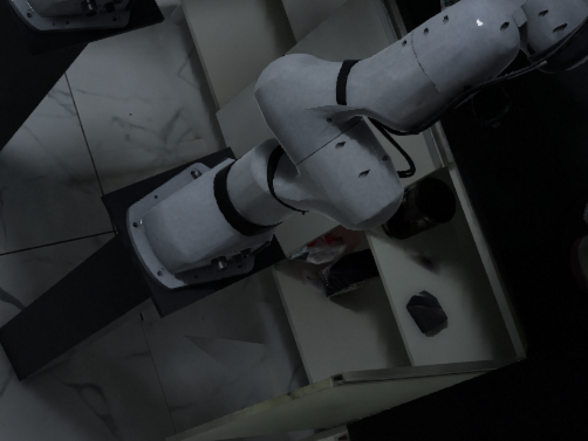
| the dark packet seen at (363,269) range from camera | 8.1 ft. |
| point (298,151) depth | 4.9 ft. |
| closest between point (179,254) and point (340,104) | Point (340,104). |
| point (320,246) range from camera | 8.2 ft. |
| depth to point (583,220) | 6.7 ft. |
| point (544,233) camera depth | 6.5 ft. |
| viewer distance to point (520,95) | 6.8 ft. |
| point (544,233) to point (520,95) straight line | 0.9 ft. |
